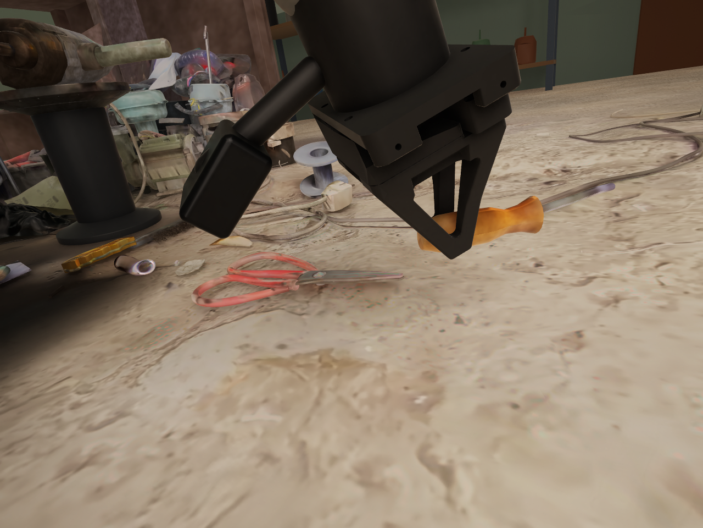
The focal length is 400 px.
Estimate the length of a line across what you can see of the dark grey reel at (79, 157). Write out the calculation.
True size ~ 22.0 cm
Edges: (61, 84), (100, 241)
Size in pixels = sqrt((100 - 61)**2 + (241 - 84)**2) = 162 px
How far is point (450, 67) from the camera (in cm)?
15.8
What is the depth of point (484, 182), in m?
0.199
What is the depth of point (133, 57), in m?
0.557
